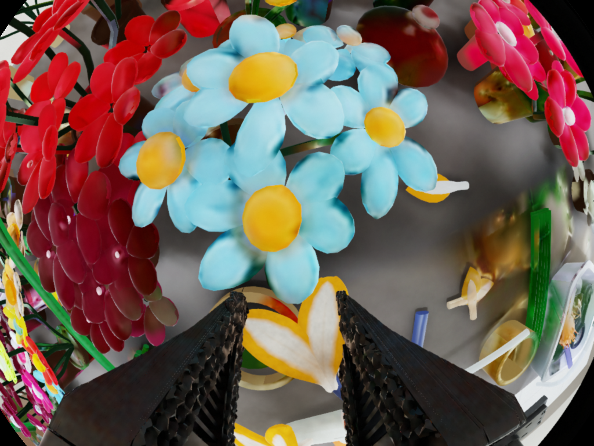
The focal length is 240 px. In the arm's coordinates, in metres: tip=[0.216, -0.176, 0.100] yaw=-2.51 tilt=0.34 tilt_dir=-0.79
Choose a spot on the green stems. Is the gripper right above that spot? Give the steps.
Green stems: pixel (538, 275)
Where the gripper would land: (296, 262)
Gap right in the image ≈ 0.238 m
Gap up in the image ≈ -0.020 m
Image right, in the arm's axes = (cos(yaw), sin(yaw)) = (cos(-2.51), sin(-2.51)) = (-0.807, -0.590)
Image up, in the arm's axes = (-sin(yaw), cos(yaw)) = (0.590, -0.807)
Move = gap right · image right + gap up · image up = 0.238 · (-0.807, -0.590) + (-0.020) · (0.590, -0.807) = (-0.204, -0.124) m
New position = tip + move = (0.216, -0.176) + (-0.204, -0.124) = (0.012, -0.300) m
Distance to move = √((-0.204)² + (-0.124)²) = 0.239 m
Lined up (within 0.02 m)? 0.239 ≥ 0.02, so no
